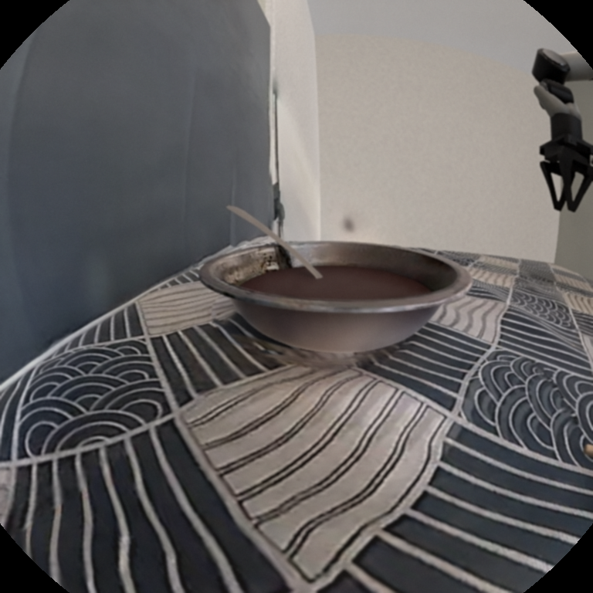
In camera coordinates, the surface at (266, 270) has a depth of 19.2 cm.
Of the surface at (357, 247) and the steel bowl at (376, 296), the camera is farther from the surface at (357, 247).
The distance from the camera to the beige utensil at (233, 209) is 25.1 cm.
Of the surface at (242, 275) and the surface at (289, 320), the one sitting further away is the surface at (242, 275).
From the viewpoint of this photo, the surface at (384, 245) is 19.7 cm away.
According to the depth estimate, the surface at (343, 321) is 9.0 cm from the camera.
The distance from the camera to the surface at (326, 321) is 9.1 cm.
